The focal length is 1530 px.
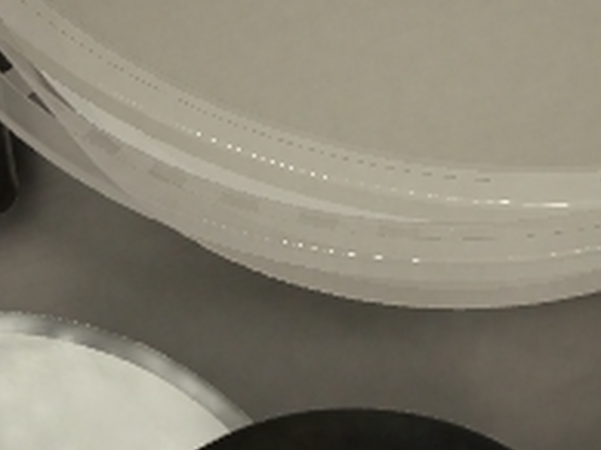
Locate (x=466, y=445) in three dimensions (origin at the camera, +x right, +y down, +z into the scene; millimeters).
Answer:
(22, 30, 206)

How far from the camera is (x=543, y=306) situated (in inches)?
13.14

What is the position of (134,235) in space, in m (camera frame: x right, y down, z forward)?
(-0.038, 0.002, 0.352)

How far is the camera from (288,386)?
1.085 ft

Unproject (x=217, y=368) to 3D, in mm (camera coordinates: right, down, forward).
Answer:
(-18, 31, 335)

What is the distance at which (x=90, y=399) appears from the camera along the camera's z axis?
0.27 m

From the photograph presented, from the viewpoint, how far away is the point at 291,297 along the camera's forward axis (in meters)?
0.34

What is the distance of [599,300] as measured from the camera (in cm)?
33.3

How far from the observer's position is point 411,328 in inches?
13.17

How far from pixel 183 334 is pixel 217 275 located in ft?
0.05

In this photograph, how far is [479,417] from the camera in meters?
0.32

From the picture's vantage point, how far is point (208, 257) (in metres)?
0.35

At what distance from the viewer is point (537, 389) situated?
0.33 metres
